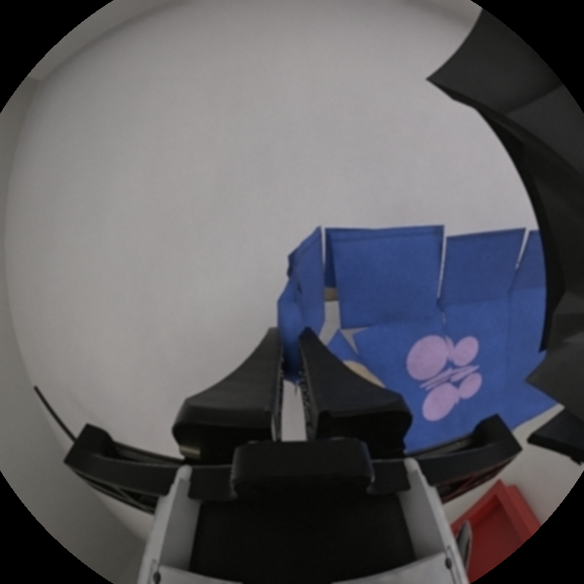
Operator: Which is more close to camera, the point at 402,312 or the point at 442,232?
1: the point at 402,312 2: the point at 442,232
Robot: 2
Operator: i need the depth for the point at 432,350
1: 7.2in 2: 1.7in 3: 14.9in 4: 3.5in
Robot: 1
Operator: Tell me the distance from the viewpoint to the point at 407,366.
1: 7.4in 2: 4.8in 3: 3.1in
Robot: 1
Operator: The point at 455,249 vs the point at 428,388, which is nearer the lens?
1: the point at 428,388 2: the point at 455,249
Robot: 2
